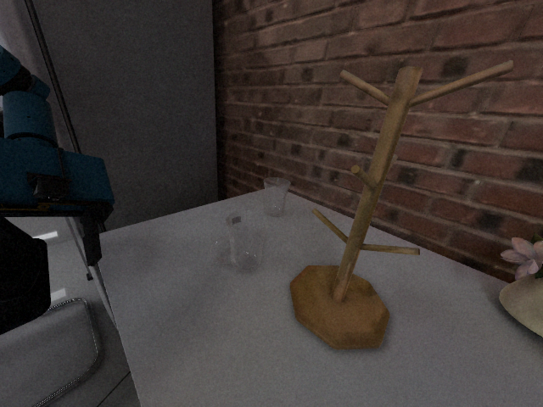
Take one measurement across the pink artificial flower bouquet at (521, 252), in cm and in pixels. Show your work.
Physical size ≈ 6.4 cm
Edge pixels: (521, 238), (521, 278)
Size in the image = 278 − 238 = 40 px
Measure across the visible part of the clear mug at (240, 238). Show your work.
Physical size ≈ 11.3 cm
Edge pixels: (232, 264), (250, 210)
Size in the image = √((250 − 232)² + (264 − 210)²) = 57 px
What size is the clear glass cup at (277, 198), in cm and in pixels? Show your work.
Physical size ≈ 12.3 cm
Edge pixels: (277, 177), (277, 216)
Size in the image = 216 − 177 = 39 px
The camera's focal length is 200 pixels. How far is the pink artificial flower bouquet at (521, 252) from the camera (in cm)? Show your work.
Distance from the camera = focal length × physical size / size in the image = 200 × 6.4 / 40 = 32.0 cm
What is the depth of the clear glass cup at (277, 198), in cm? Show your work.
Distance from the camera = focal length × physical size / size in the image = 200 × 12.3 / 39 = 63.1 cm
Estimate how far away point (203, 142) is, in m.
0.89
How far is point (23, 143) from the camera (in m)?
0.24
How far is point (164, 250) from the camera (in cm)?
42.5
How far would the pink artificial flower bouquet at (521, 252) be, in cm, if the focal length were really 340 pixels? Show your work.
Distance from the camera = focal length × physical size / size in the image = 340 × 6.4 / 40 = 54.4 cm
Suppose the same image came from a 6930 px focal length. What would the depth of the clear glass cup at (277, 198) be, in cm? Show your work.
Distance from the camera = focal length × physical size / size in the image = 6930 × 12.3 / 39 = 2185.6 cm
